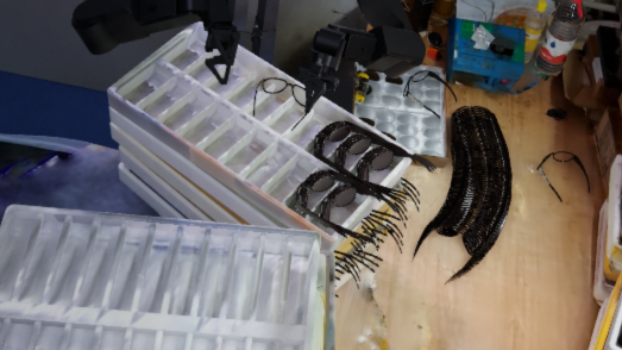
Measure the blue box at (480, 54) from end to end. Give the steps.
True size ~ 25.4 cm
Edge pixels: (446, 50), (524, 60)
Apparent size = sqrt((524 - 446)**2 + (60 - 50)**2) = 79 px
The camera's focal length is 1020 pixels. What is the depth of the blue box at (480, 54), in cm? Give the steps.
Depth = focal length * true size / apparent size = 1020 * 25.4 / 79 = 327.9 cm
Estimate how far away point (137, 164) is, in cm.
276.8
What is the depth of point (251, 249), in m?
2.277
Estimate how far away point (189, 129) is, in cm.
255.4
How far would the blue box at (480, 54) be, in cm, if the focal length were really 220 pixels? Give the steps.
Depth = focal length * true size / apparent size = 220 * 25.4 / 79 = 70.7 cm
